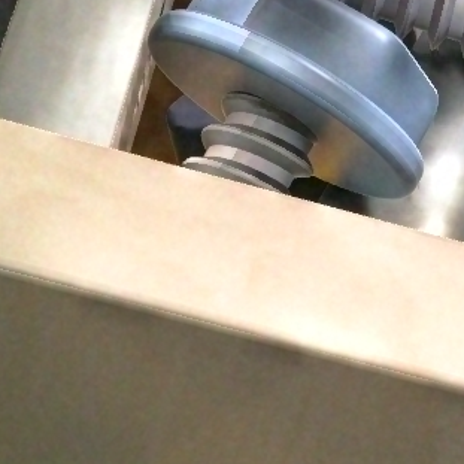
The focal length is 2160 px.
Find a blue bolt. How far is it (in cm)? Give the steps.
Location: (351, 111)
Endpoints: (147, 46), (432, 122)
Size in the image = √((432 − 147)² + (122 − 46)²) = 295 px
Physical size ≈ 3.2 cm
Depth = focal length × physical size / size in the image = 2160 × 3.2 / 295 = 23.4 cm
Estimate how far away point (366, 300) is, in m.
0.14
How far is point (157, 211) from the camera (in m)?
0.14
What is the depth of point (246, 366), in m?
0.14
